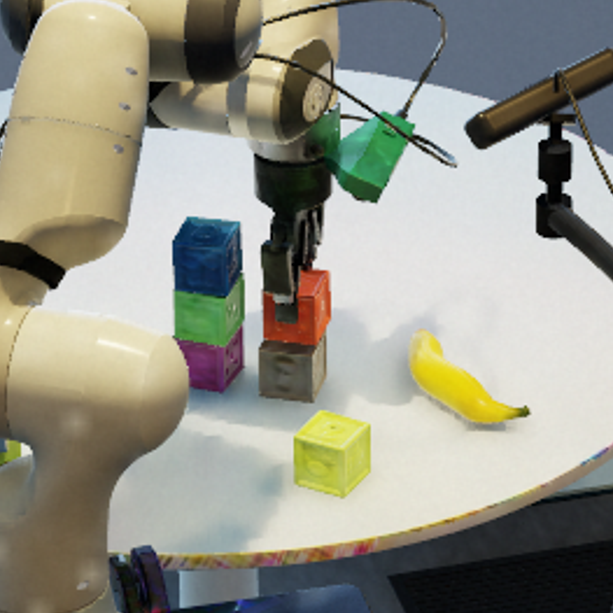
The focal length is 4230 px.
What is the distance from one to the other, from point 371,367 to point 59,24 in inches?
34.50

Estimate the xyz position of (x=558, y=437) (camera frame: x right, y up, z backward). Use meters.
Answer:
(0.238, -0.124, -4.017)

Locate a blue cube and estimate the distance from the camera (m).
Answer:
[199,262], 4.034 m

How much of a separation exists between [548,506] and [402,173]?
90.8 cm

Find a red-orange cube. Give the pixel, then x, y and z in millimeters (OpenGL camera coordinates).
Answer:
[318,285], at (11, 20, -4035)

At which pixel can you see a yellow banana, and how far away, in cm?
(448, 378), 404.6 cm

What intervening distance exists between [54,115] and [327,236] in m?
1.07

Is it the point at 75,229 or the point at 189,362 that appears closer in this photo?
the point at 75,229

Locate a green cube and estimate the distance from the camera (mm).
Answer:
(201, 318), 4060 mm

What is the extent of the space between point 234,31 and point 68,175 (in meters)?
0.20

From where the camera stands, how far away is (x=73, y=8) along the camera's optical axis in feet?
11.00

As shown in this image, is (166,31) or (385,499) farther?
(385,499)

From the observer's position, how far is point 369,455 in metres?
3.96

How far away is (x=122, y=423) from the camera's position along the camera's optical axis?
10.780 ft

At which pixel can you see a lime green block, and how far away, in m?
[322, 458], 3.919 m

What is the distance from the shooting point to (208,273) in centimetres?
403.6

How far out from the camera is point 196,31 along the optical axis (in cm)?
340.2

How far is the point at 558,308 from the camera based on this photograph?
4.23 metres

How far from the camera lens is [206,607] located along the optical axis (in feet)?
12.24

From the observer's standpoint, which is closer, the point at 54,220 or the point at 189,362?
the point at 54,220

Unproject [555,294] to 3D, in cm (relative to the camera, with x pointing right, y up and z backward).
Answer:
(25.0, 1.2, -425.4)

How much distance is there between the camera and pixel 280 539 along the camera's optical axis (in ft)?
12.70
